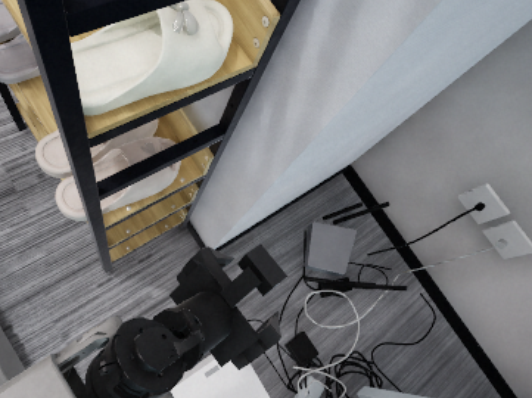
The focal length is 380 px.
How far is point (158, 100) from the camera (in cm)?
46.9
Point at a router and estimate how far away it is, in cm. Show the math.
Location: (338, 245)
Edges: (323, 272), (332, 225)
Apparent span = √((332 − 323)² + (272 − 225)²) = 48 px
True span ≈ 18.1 cm
Depth = focal length × true span ÷ apparent span = 380 × 18.1 ÷ 48 = 143.3 cm
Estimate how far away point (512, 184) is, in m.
1.04
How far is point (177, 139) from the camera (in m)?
0.88
